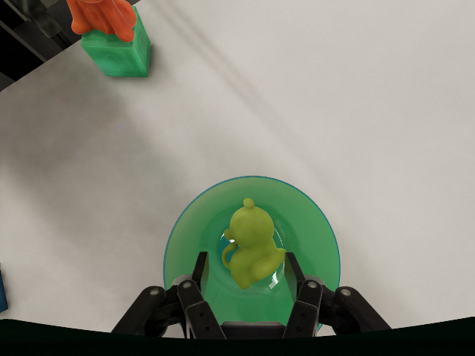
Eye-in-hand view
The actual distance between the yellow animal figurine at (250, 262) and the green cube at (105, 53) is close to 284 mm.
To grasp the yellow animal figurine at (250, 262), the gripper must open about 72 mm.
